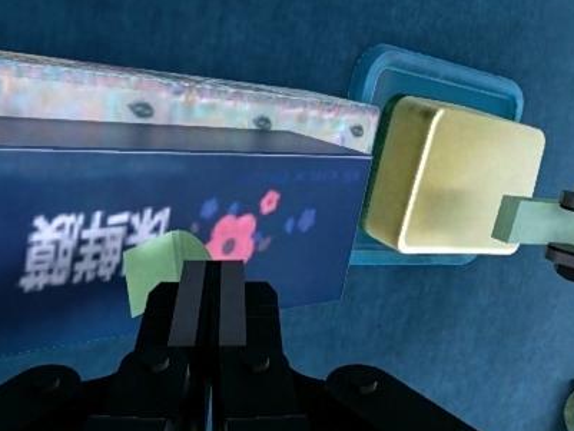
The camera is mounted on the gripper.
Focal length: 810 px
camera range to the dark blue long box seen at column 6, row 221:
18.7 cm.
the surface at column 302, row 287 vs the light green block seen at column 514, row 212 farther:
The light green block seen at column 514, row 212.
the surface at column 281, row 131/the surface at column 513, row 199 closer to camera:
The surface at column 281, row 131.
straight-line distance the surface at column 140, row 218 to the dark blue long box seen at column 6, row 221:
3.8 cm.
foreground pick, the surface at column 355, row 126 vs the surface at column 16, row 95:
The surface at column 16, row 95.
farther item, the surface at column 140, row 218 vs the surface at column 246, row 289:
The surface at column 140, row 218.
measured distance the surface at column 246, row 289 to the light green block seen at column 514, row 212:
20.6 cm.
